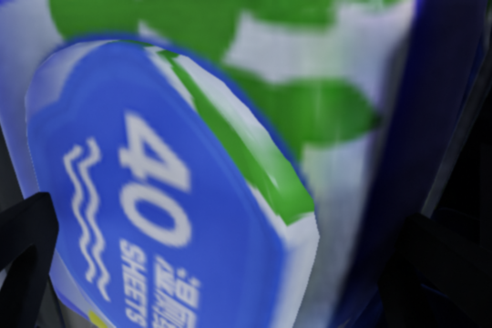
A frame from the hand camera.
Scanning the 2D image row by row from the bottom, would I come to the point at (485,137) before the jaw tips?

no

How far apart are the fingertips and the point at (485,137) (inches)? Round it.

14

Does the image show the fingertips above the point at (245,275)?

yes

